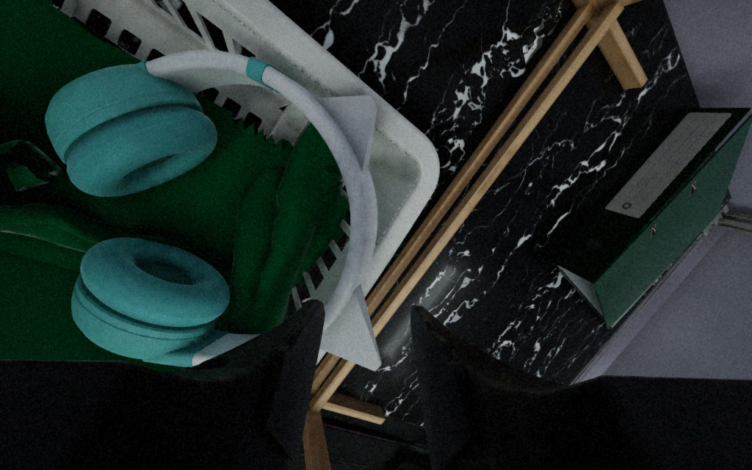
**Question:** Between the surface at x=25, y=54 and the wooden rack at x=609, y=34, which sits closer to the tool tip?
[1] the surface at x=25, y=54 [2] the wooden rack at x=609, y=34
**Answer:** [1]

**Question:** Is the surface at x=569, y=161 to the gripper's left or to its right?
[1] left [2] right
**Answer:** [2]

**Question:** Tell me whether the surface at x=411, y=219 sits left of the fingers.
[1] No [2] Yes
**Answer:** [1]

**Question:** Tool tip moves 4.7 centimetres along its heading. Still short of the surface at x=411, y=219 afterwards?
[1] No [2] Yes
**Answer:** [2]

**Question:** How far ahead of your fingertips is the surface at x=569, y=161, counting only the way the gripper faces?
[1] 21 centimetres [2] 45 centimetres [3] 14 centimetres [4] 31 centimetres
**Answer:** [4]

